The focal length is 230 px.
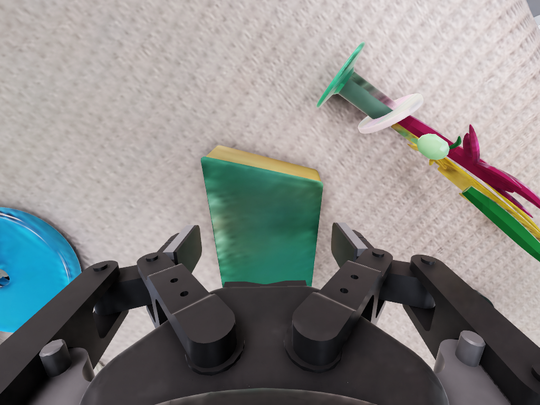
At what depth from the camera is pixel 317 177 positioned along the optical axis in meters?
0.15

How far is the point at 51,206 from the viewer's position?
0.17 metres

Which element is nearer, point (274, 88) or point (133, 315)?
point (274, 88)

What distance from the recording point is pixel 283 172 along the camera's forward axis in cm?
14.4

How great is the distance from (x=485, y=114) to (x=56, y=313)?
0.25 meters

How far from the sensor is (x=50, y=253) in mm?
167

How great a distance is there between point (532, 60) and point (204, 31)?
0.705 feet

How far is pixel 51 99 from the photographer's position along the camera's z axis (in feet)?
0.49

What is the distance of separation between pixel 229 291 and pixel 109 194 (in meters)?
0.14

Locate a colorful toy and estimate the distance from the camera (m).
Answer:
(425, 142), 0.115 m

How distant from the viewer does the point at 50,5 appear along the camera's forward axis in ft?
0.44

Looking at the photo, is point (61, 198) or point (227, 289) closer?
point (227, 289)

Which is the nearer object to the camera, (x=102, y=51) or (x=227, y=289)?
(x=227, y=289)

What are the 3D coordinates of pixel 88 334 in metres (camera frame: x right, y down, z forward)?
(-0.061, 0.044, 0.075)

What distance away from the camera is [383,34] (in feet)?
0.47

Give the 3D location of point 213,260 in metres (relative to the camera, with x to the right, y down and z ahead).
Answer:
(-0.047, 0.048, 0.187)

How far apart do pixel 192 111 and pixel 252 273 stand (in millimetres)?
120

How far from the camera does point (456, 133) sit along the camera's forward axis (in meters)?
0.16
